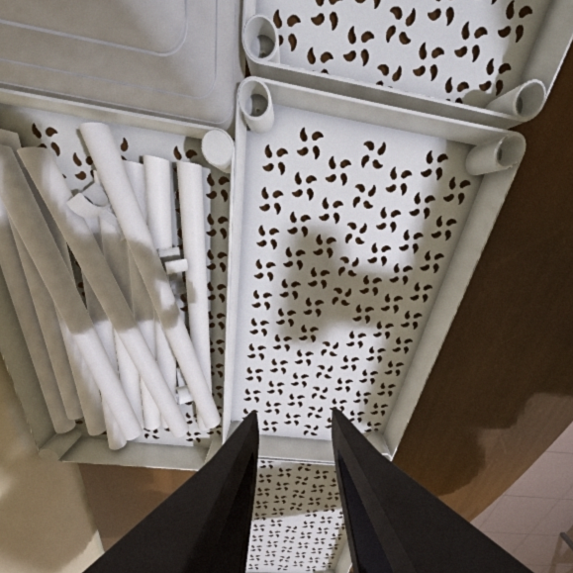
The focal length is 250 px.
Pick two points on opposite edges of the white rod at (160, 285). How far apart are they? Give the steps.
Physical size ≈ 26.0 cm
Endpoints: (92, 122), (218, 424)
Size in the image = sqrt((218 - 92)^2 + (424 - 122)^2) = 327 px
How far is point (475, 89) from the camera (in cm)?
18.4
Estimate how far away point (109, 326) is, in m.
0.236
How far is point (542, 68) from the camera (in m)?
0.166
